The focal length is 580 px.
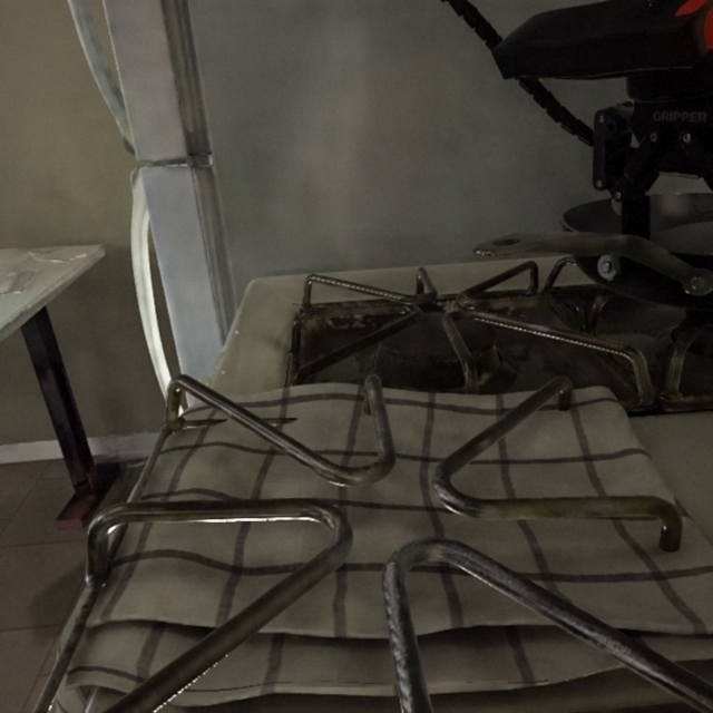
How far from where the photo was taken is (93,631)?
195mm

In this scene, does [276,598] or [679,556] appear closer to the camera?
[276,598]

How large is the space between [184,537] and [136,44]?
0.480 meters

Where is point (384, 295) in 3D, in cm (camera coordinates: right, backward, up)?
(2.2, -44.6, 4.7)

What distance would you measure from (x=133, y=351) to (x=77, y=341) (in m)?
0.171

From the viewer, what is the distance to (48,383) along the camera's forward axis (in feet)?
5.148

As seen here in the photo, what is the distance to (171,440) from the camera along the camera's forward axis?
0.301 metres

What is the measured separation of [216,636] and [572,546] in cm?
13.9

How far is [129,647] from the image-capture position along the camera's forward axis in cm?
18.6

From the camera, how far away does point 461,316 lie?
39.7 centimetres

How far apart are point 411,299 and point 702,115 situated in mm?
213

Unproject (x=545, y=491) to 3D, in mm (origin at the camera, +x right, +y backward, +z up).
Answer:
(83, -256, -60)

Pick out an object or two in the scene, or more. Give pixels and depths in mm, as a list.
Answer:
- frying pan [626,265]: 369 mm
- grate [547,300]: 415 mm

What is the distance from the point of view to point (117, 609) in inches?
7.61

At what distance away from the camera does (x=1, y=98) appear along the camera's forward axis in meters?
1.551

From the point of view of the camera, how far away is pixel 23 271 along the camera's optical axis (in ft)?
4.547

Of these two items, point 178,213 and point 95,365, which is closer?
point 178,213
